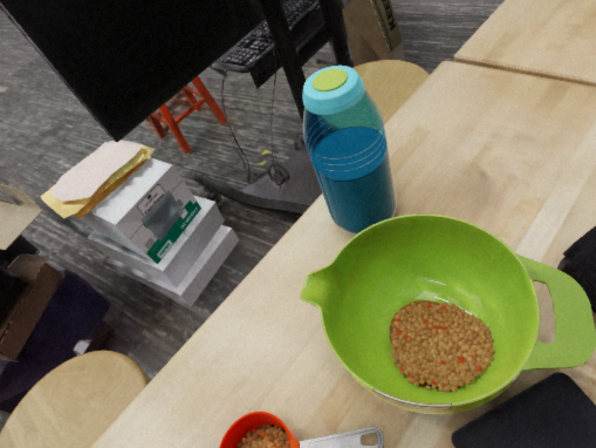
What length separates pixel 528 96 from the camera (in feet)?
2.040

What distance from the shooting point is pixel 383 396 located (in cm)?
35.3

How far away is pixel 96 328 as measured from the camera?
156.9cm

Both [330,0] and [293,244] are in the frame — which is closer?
[293,244]

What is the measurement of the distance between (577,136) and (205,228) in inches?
55.05

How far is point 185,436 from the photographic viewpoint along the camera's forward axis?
468 mm

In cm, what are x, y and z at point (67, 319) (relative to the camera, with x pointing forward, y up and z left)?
(163.4, -34.7, 86.2)

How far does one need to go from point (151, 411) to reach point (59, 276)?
139.8 cm

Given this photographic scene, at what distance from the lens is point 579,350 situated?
337mm

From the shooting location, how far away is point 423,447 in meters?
0.401

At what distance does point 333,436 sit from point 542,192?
374mm

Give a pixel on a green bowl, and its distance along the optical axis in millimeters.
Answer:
[402, 313], 468 millimeters

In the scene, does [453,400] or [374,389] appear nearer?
[374,389]

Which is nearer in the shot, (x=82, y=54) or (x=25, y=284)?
(x=82, y=54)

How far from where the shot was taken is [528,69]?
66.3 cm

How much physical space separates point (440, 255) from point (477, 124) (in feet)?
0.849

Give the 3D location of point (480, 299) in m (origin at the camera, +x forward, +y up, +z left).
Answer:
(0.445, -0.075, -0.189)

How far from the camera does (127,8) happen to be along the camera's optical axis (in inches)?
41.21

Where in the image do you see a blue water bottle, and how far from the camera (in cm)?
[355,184], 47.5 cm
